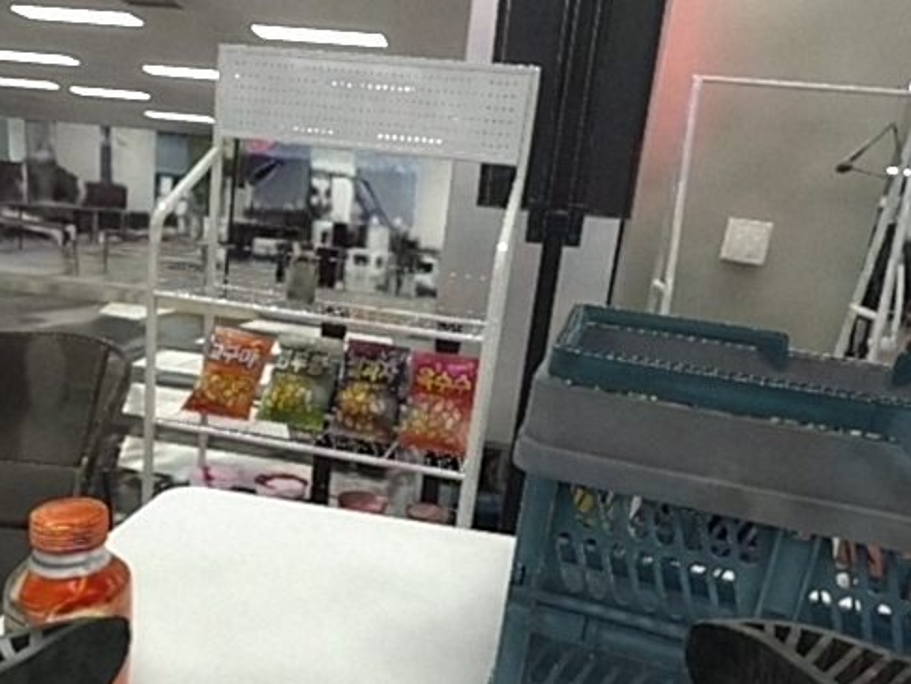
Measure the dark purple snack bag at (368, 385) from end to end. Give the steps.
Real size ≈ 23.0 cm
Edge pixels: (358, 438), (378, 342)
Apparent size = √((378 - 358)² + (438 - 342)²) = 98 px
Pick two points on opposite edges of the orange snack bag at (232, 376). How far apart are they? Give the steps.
Real size ≈ 13.5 cm
Edge pixels: (204, 366), (258, 385)
Apparent size = √((258 - 204)² + (385 - 366)²) = 57 px
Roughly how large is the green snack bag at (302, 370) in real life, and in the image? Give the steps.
Real size ≈ 22.0 cm
Edge pixels: (288, 425), (312, 335)
Apparent size = √((312 - 288)² + (425 - 335)²) = 93 px
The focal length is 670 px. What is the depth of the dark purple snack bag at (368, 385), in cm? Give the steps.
Distance = focal length × real size / apparent size = 670 × 23.0 / 98 = 157.2 cm
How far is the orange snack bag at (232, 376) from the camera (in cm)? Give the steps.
Distance = focal length × real size / apparent size = 670 × 13.5 / 57 = 158.7 cm
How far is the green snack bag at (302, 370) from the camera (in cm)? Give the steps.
Distance = focal length × real size / apparent size = 670 × 22.0 / 93 = 158.5 cm
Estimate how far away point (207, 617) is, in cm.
50.9
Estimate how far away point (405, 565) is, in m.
0.62
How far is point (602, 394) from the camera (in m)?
0.33
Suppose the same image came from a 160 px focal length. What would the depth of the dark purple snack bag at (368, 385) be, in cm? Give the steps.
Distance = focal length × real size / apparent size = 160 × 23.0 / 98 = 37.6 cm
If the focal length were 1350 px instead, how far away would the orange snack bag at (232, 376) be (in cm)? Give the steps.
Distance = focal length × real size / apparent size = 1350 × 13.5 / 57 = 319.7 cm
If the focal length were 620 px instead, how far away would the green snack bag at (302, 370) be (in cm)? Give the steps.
Distance = focal length × real size / apparent size = 620 × 22.0 / 93 = 146.7 cm
